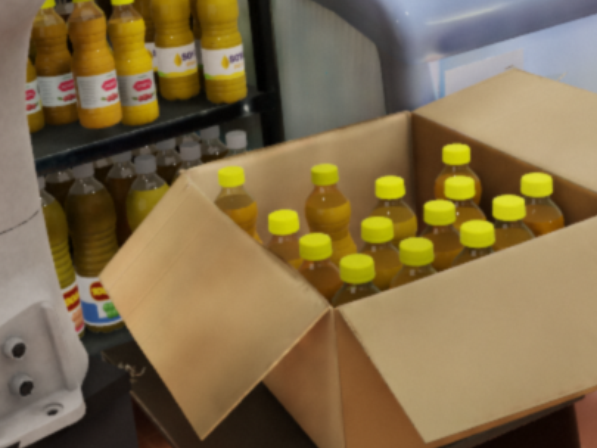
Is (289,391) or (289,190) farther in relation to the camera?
(289,190)

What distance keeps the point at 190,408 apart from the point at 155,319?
161mm

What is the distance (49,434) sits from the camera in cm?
67.8

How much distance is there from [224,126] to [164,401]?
766mm

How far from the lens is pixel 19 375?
0.68 meters

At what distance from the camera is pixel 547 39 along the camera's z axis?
146.9 centimetres

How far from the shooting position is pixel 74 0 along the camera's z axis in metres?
1.29

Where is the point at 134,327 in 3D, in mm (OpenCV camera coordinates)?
(-178, 113, 1053)

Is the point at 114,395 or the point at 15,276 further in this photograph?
the point at 114,395

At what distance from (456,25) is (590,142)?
31.0 centimetres

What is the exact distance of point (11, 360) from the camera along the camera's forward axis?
0.67 metres

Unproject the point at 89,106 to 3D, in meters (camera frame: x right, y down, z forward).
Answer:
(-0.294, -0.164, 1.334)

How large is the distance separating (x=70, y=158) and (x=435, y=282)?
645 mm

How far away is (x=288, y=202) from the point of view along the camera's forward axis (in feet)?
4.23

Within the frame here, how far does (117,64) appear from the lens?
1.38 m

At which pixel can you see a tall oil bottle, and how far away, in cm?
(217,25), 143.1 cm

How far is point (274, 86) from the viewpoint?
153.6cm
